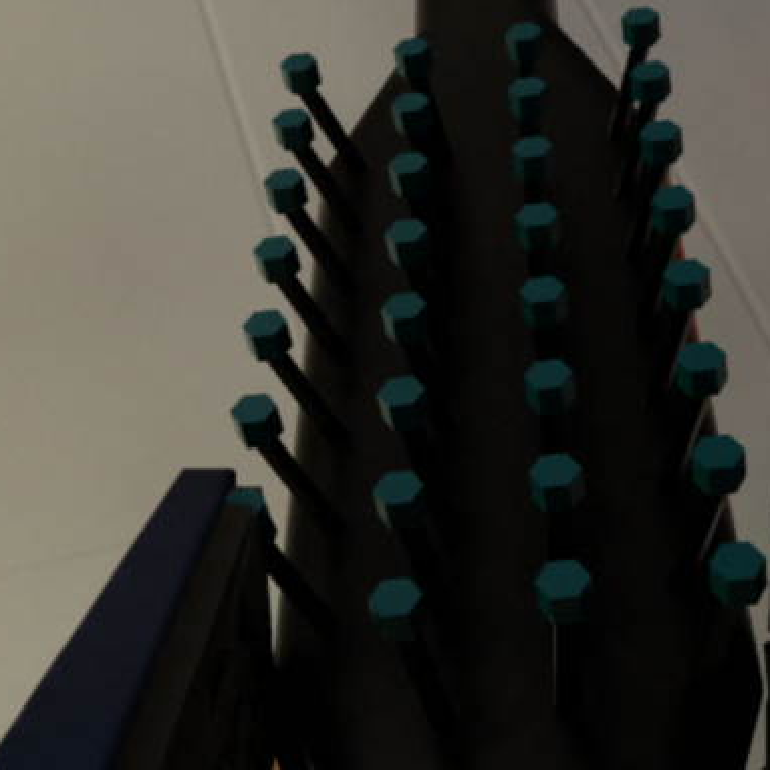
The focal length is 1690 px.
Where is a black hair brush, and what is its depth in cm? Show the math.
Pixel: (434, 642)
Edges: (272, 368), (709, 284)
Apparent span = sqrt((709 - 272)^2 + (368 - 284)^2) = 445 px
True span: about 3.3 cm
Distance = focal length * true span / apparent span = 1690 * 3.3 / 445 = 12.5 cm
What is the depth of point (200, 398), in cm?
113.6
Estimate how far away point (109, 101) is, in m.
1.334
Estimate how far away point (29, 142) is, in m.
1.306
